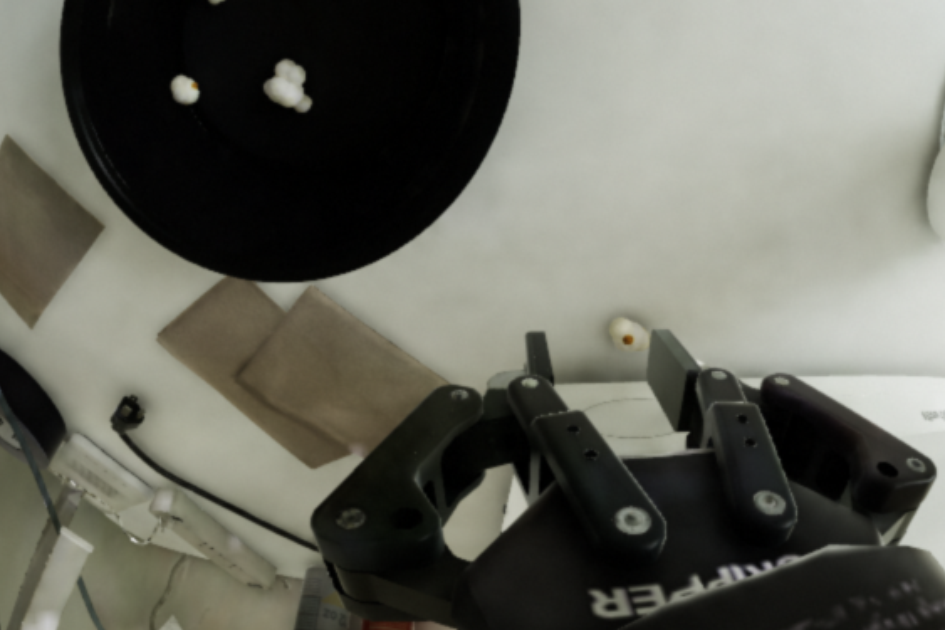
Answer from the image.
left or right of the jaws: the brown rectangular sheet at [363, 402]
left
The gripper must shift which way to line up with the black power cord at [126, 420], left or right?
left
left/right + up/down from the tool axis to the brown square at [12, 215]
Use millimetres.
left by 377 mm, up by 72 mm
Does pixel [17, 303] lie left or right of the jaws?
left
distance left right from fingers to pixel [808, 301]? Use millimetres.
right by 160 mm
Tell me the up/down offset of the black power cord at [126, 420] relative to the end effector's line of sight in the wrist image. Use millimetres.
down by 108 mm
Find how much the brown rectangular sheet at [363, 402] is above or below the end effector axis, per the wrist camera. Use millimetres.
down by 82 mm
What's the forward offset of the black power cord at [126, 420] from the fingertips along the tool axis? Use millimetres.
about 84 mm
